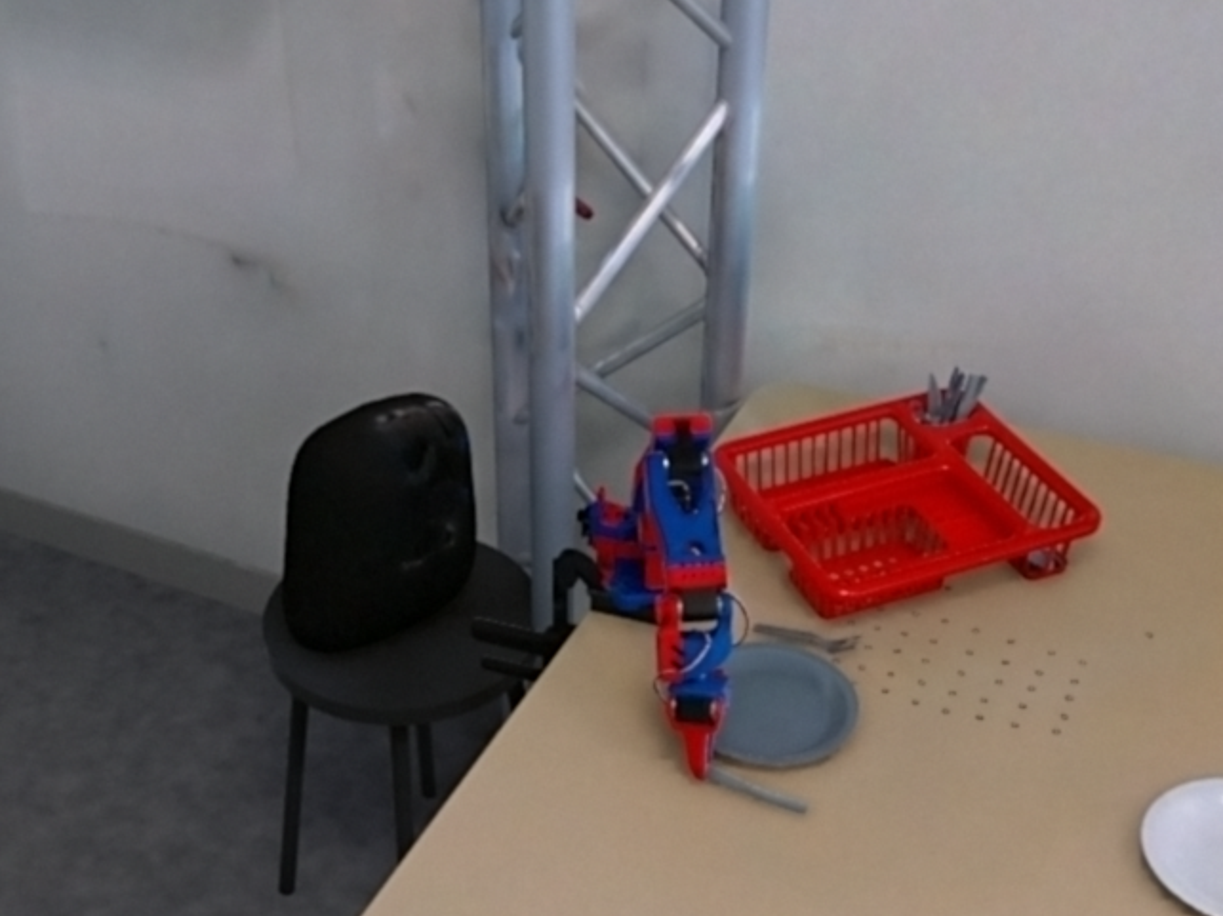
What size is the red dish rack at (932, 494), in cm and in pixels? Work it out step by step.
Actual size: about 30.0 cm
Edge pixels: (756, 540), (1054, 468)
Size in pixels = sqrt((1054 - 756)^2 + (540 - 468)^2) = 307 px
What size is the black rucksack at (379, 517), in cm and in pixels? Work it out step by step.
Actual size: about 28.6 cm
Edge pixels: (379, 400), (379, 641)
Size in pixels = 641 - 400 = 241 px
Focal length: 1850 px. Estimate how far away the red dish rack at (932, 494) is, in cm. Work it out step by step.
Distance = focal length * actual size / size in pixels = 1850 * 30.0 / 307 = 180.8 cm
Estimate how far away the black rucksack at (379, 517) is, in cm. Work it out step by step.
Distance = focal length * actual size / size in pixels = 1850 * 28.6 / 241 = 219.5 cm
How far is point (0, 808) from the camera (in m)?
2.74
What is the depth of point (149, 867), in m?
2.63
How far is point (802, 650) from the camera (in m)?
1.75
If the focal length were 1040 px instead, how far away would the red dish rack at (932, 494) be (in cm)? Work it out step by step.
Distance = focal length * actual size / size in pixels = 1040 * 30.0 / 307 = 101.6 cm
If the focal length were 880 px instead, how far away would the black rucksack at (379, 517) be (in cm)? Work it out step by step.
Distance = focal length * actual size / size in pixels = 880 * 28.6 / 241 = 104.4 cm
